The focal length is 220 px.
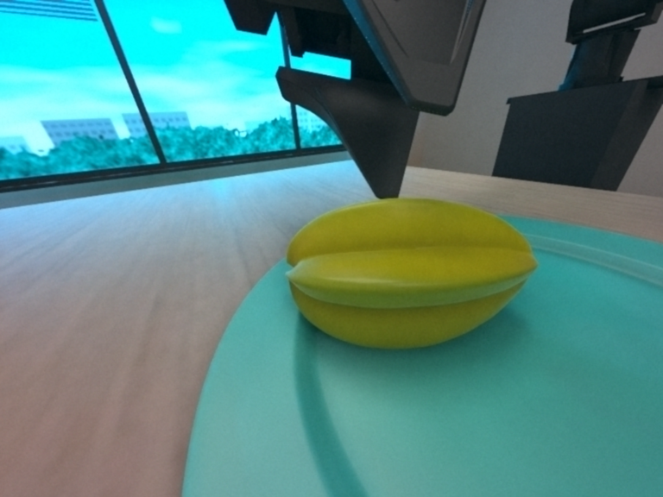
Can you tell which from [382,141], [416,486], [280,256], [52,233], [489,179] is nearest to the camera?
[416,486]

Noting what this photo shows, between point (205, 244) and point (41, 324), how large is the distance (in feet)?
0.346

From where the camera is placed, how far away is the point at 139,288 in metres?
0.151

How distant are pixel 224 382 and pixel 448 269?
0.081 meters

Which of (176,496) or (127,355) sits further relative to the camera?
(127,355)

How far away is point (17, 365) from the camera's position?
10.3 cm

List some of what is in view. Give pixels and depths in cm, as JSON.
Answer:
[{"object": "yellow starfruit", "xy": [466, 268], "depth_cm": 6.7}]

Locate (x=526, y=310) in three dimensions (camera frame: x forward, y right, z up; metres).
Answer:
(0.100, 0.088, -0.028)

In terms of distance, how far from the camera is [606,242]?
0.444ft

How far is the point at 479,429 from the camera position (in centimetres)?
6.3

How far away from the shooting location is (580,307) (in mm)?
99

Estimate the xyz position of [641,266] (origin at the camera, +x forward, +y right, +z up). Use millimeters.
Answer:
(117, 164, -9)

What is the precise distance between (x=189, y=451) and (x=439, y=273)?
0.272 ft

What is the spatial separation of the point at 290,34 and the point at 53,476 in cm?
22.3

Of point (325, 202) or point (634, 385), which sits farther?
point (325, 202)

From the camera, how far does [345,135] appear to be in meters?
0.136

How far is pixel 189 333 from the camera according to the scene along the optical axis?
4.43 inches

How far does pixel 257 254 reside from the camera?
0.598 feet
